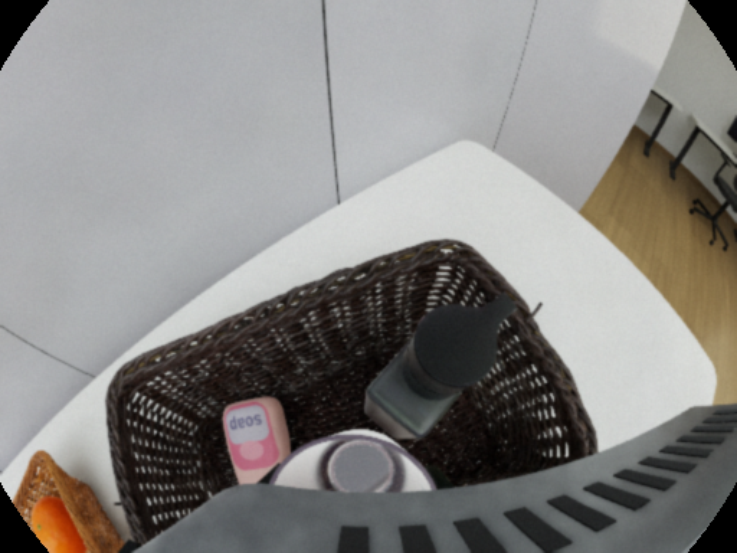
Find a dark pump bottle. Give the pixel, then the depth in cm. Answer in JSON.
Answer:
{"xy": [469, 337], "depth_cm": 9.9}

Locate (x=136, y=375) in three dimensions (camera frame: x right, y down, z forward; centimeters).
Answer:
(-15.8, 6.7, 14.5)

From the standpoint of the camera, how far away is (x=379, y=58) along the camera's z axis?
0.231 metres

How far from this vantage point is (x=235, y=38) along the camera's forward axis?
143mm

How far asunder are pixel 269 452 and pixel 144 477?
0.099m

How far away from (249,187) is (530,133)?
59.7cm

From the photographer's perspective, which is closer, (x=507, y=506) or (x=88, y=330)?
(x=507, y=506)

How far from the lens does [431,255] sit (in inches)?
7.66

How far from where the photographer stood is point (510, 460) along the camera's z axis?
0.172m

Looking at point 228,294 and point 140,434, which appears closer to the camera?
point 140,434

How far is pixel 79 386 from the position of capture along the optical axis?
229 mm

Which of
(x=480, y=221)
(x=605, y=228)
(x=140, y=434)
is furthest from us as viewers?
(x=605, y=228)

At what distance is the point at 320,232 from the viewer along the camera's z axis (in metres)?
0.332

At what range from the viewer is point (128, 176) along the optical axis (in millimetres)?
163

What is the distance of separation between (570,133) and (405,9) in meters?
0.554

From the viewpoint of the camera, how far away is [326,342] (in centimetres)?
20.3

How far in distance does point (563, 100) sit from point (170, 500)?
2.743 ft

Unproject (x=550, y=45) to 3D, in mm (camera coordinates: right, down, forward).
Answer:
(338, -429, 342)
